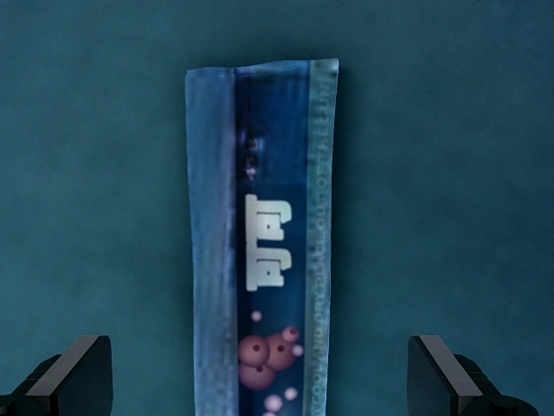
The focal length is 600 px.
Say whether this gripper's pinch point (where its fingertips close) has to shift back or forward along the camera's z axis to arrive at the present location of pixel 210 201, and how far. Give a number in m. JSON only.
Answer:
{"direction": "forward", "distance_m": 0.046}

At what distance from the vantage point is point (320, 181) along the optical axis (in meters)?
0.20

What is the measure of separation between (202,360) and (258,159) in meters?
0.07

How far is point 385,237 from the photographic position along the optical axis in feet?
0.76

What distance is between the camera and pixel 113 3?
0.22m

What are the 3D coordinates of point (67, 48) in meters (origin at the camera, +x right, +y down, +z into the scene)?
(-0.077, -0.058, 0.220)

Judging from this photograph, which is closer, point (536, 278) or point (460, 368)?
point (460, 368)

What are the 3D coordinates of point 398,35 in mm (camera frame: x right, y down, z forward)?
(44, -63, 218)

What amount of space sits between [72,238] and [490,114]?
16.6 centimetres

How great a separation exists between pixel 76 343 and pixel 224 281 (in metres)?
0.07

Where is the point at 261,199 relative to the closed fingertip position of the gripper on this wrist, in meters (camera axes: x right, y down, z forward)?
(-0.001, -0.045, 0.046)

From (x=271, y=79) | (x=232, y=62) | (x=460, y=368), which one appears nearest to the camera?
(x=460, y=368)

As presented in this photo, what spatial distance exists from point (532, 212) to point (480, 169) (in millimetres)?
27

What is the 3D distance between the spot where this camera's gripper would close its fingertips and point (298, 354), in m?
0.06

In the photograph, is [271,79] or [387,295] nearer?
[271,79]

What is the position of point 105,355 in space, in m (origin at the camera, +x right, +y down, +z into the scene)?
(-0.043, 0.037, 0.151)

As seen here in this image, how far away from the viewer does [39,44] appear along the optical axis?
22.0 centimetres

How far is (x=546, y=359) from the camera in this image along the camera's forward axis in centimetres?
23.9

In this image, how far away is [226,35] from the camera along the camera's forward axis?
21.8 centimetres

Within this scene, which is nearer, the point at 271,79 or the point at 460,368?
the point at 460,368

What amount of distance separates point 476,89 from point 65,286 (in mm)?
174

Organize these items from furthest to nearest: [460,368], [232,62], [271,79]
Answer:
[232,62] → [271,79] → [460,368]

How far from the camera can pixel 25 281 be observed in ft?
0.77

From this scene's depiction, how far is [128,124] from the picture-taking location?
0.737 feet

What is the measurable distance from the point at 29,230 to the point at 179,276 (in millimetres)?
60

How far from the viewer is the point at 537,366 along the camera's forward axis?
0.785 ft

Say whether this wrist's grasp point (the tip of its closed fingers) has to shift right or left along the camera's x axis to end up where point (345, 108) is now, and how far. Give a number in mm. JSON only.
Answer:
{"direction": "right", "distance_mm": 30}
